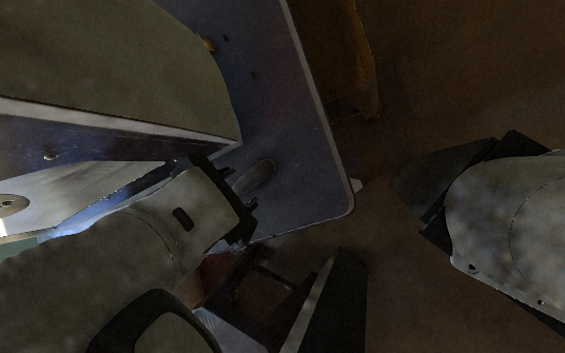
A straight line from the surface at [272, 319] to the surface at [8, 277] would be 31.8 inches long.
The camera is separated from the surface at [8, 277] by 5.3 inches.
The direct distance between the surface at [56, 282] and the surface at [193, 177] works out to 4.2 inches.
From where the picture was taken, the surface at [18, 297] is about 5.1 inches away.
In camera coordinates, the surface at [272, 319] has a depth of 32.5 inches.
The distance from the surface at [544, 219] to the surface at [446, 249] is 7.3 inches.
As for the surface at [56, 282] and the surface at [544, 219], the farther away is the surface at [544, 219].
